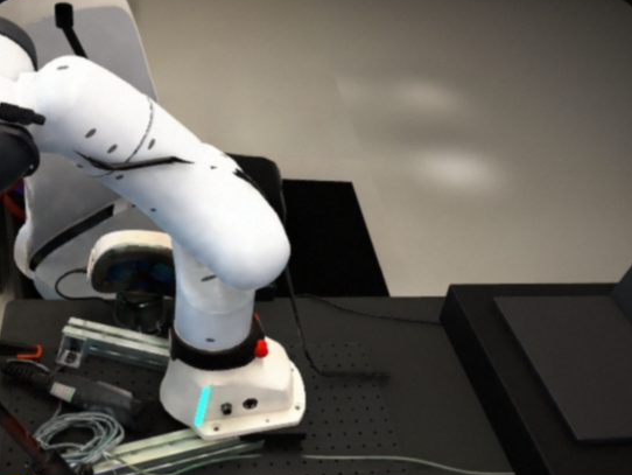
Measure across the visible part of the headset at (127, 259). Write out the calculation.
Actual size ≈ 11.1 cm
Opposite edges: (125, 292), (129, 229)
Size in the image = sqrt((129 - 125)^2 + (292 - 229)^2) = 63 px
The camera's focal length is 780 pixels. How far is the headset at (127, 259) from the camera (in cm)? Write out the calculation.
Depth = focal length * actual size / size in the image = 780 * 11.1 / 63 = 137.4 cm
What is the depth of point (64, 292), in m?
1.817
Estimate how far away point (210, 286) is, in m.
1.043
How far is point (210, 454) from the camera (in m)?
1.145
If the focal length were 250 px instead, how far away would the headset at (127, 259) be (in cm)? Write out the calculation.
Depth = focal length * actual size / size in the image = 250 * 11.1 / 63 = 44.0 cm
